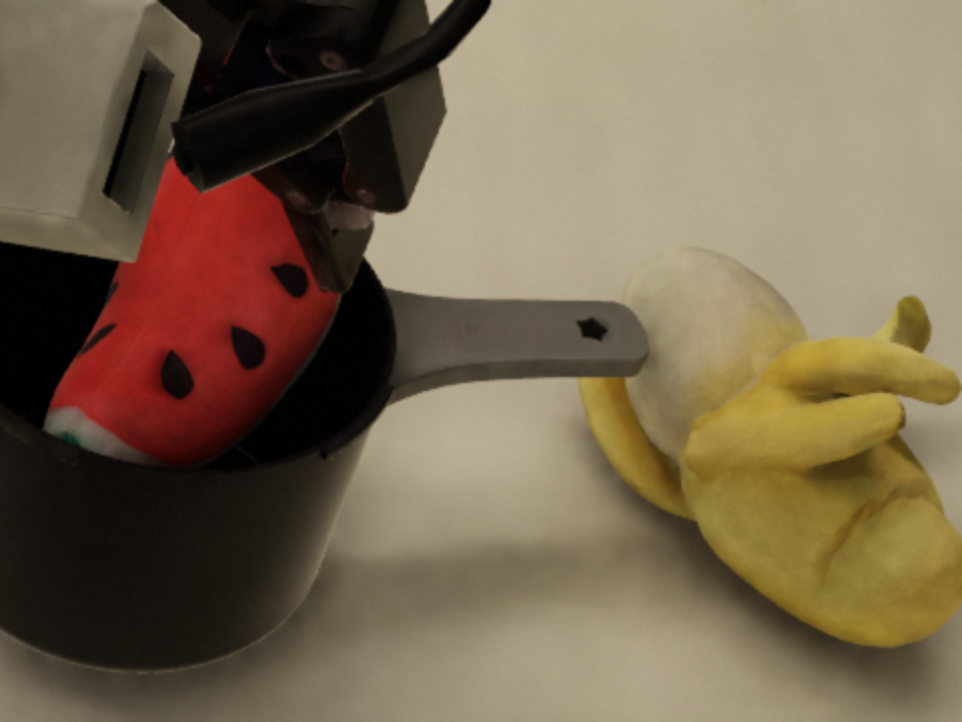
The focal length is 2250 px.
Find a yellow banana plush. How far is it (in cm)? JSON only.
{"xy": [786, 424], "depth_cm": 57.1}
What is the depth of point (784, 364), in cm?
58.6
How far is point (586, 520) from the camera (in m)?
0.62
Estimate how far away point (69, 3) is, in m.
0.33
